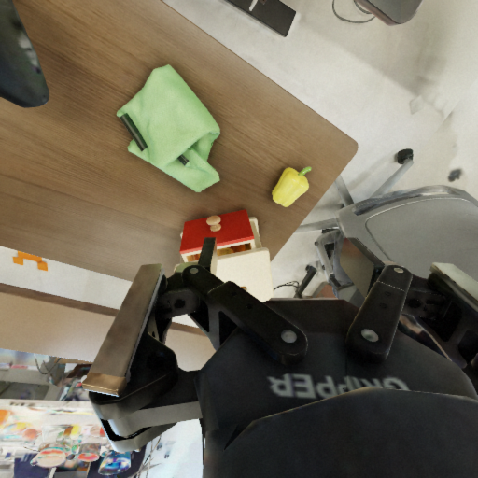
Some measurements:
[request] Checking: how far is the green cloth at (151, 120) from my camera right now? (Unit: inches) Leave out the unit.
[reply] 12.4
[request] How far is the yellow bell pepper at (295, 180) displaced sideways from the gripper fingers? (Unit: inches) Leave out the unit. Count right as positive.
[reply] 2.5
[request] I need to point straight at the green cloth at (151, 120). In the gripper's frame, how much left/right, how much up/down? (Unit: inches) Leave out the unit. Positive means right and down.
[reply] [-5.6, -3.1]
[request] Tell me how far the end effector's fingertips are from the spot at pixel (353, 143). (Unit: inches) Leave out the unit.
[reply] 12.3
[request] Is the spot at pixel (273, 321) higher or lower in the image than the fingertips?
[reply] lower
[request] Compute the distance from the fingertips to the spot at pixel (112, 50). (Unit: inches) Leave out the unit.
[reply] 12.5
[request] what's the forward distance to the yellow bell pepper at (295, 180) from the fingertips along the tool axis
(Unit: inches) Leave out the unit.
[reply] 8.4
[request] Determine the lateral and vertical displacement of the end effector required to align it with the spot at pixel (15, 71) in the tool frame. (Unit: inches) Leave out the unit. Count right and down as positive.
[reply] [-8.8, -4.6]
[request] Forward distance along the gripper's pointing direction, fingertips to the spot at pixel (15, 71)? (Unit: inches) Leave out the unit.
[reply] 4.0
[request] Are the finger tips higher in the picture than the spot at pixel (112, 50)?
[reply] no
